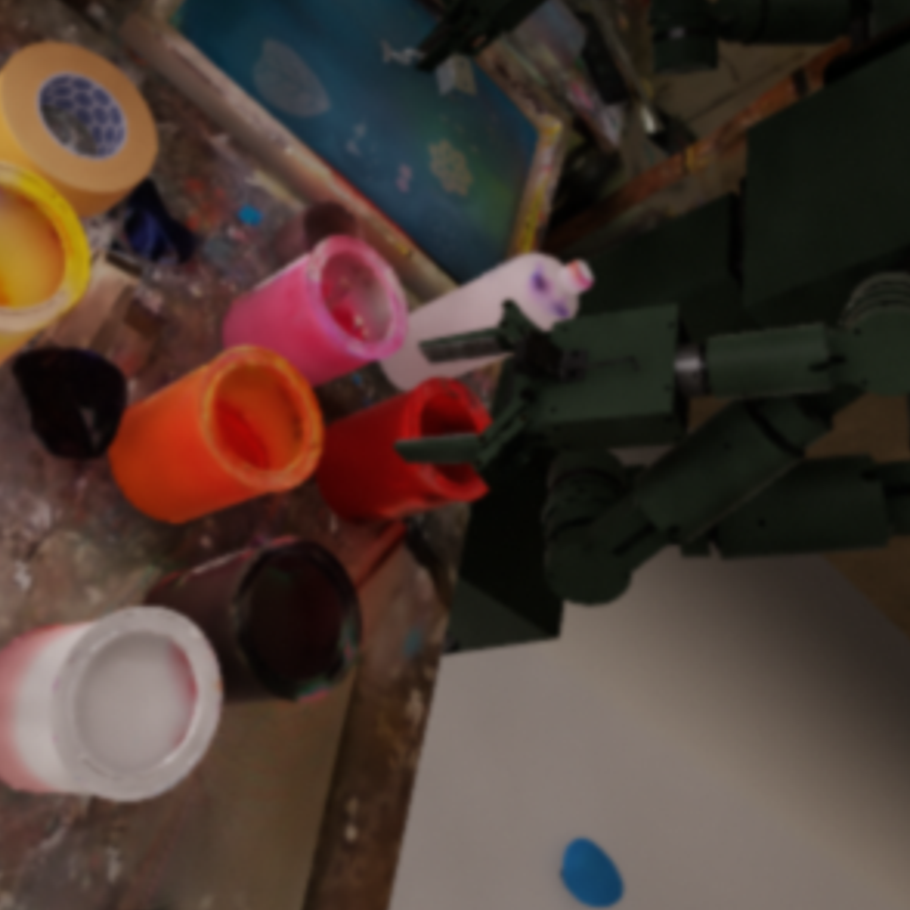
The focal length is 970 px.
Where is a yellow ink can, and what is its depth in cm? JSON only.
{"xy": [1, 255], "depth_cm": 64.2}
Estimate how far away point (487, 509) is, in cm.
151.7
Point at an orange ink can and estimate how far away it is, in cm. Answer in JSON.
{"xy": [212, 447], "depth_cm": 68.3}
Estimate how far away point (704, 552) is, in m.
0.79
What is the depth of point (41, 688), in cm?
57.5
